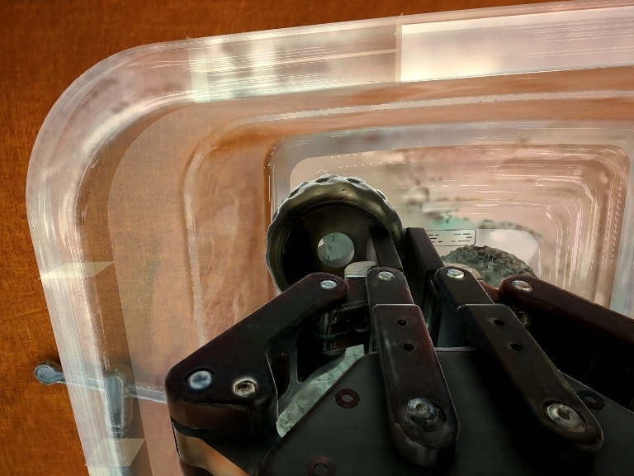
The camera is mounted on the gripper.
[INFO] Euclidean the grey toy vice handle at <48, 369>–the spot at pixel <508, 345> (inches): 11.9
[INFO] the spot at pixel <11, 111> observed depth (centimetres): 23.8
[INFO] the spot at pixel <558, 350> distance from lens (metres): 0.121
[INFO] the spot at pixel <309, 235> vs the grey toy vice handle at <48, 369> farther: grey toy vice handle at <48, 369>
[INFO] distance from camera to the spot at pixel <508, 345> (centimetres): 9.1
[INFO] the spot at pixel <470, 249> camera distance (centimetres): 20.9
